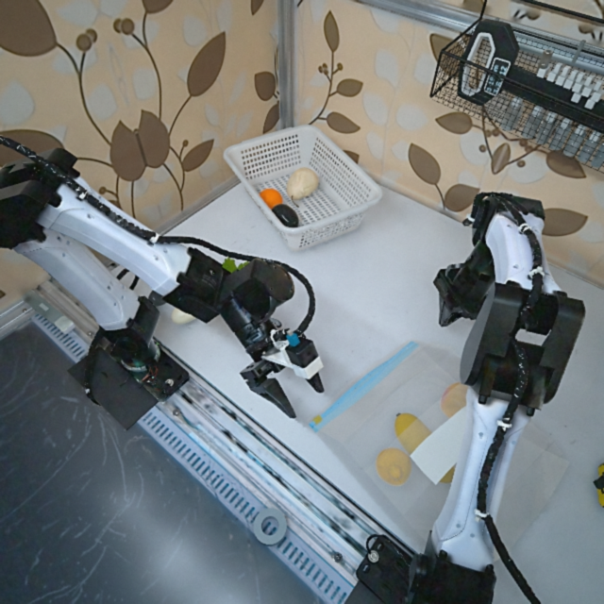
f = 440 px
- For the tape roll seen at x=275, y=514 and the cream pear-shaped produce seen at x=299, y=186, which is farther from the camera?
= cream pear-shaped produce
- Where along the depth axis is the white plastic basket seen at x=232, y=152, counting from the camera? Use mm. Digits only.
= 1085
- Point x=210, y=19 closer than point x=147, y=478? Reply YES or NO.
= NO
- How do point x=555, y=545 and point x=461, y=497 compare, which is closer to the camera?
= point x=461, y=497
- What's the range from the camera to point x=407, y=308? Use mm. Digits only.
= 922
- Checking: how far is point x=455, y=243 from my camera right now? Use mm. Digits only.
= 1039
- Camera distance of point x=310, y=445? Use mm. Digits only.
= 740
